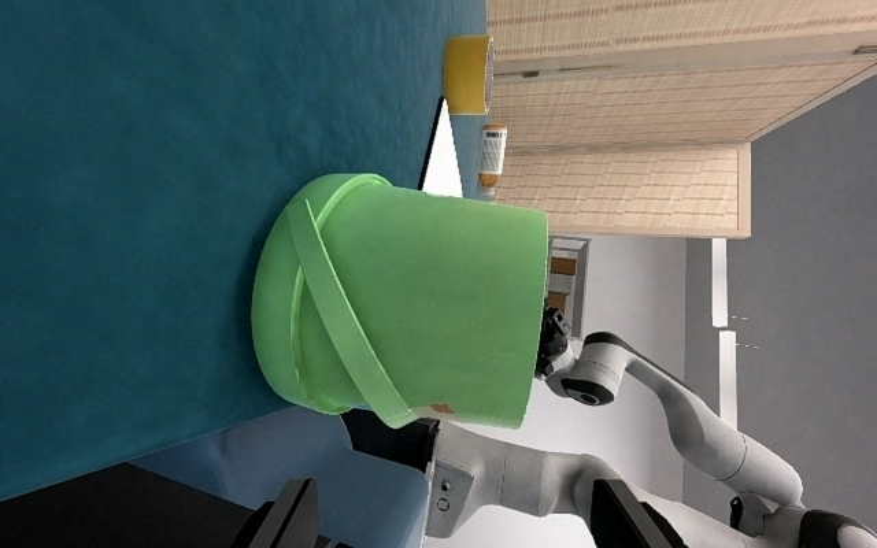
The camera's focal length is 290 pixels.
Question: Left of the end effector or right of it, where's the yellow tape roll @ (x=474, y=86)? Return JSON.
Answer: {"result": "right"}

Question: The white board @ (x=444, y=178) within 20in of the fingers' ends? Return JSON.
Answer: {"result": true}

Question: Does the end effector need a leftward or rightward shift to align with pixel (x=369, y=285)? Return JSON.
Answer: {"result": "left"}

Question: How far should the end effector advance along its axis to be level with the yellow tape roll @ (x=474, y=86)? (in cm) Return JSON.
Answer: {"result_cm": 30.1}

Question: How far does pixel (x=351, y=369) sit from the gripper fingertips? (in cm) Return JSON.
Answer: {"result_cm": 5.5}

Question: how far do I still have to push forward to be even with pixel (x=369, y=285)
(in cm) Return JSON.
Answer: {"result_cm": 3.3}

